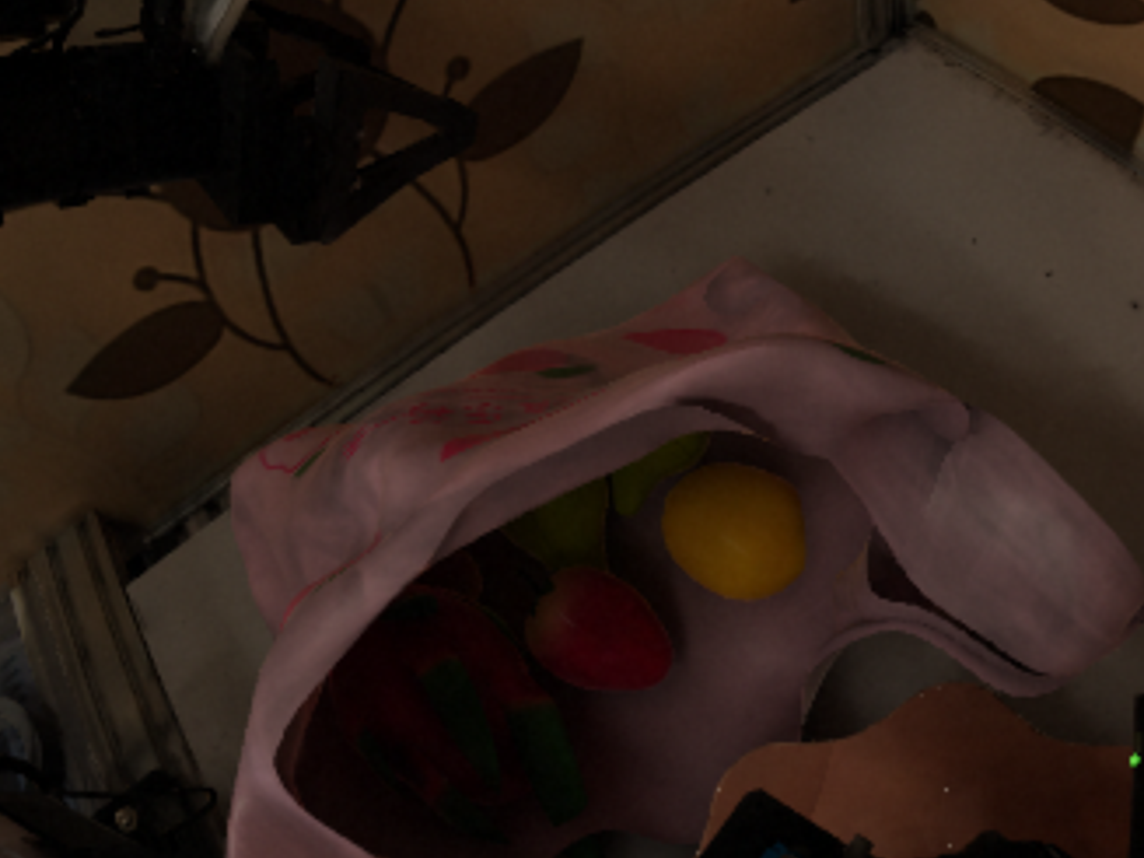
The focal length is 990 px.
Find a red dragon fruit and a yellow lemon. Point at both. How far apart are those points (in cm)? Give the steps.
Red dragon fruit: pixel (418, 660), depth ≈ 41.7 cm
Yellow lemon: pixel (750, 537), depth ≈ 45.0 cm
Difference across the image ≈ 15.7 cm
Depth difference = 45.0 − 41.7 = 3.3 cm
Straight-line distance = √(difference across the image² + depth difference²) = √(15.7² + 3.3²) = 16.0 cm
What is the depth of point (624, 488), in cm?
52.0
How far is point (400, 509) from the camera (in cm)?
29.9
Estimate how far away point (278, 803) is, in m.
0.26
